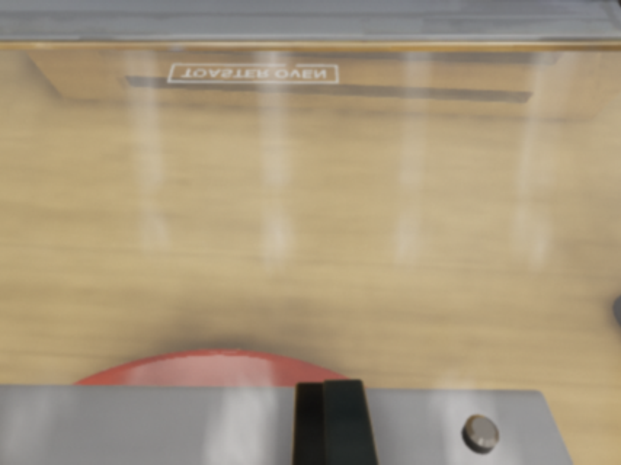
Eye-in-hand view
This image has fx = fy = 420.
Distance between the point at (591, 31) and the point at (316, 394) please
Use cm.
16.9 centimeters
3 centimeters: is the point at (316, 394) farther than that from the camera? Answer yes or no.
yes
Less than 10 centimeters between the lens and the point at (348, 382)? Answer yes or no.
yes
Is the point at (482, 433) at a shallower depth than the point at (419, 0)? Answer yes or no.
yes
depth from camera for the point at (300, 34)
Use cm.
15.4 centimeters
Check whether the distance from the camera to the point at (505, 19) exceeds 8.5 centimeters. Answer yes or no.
yes
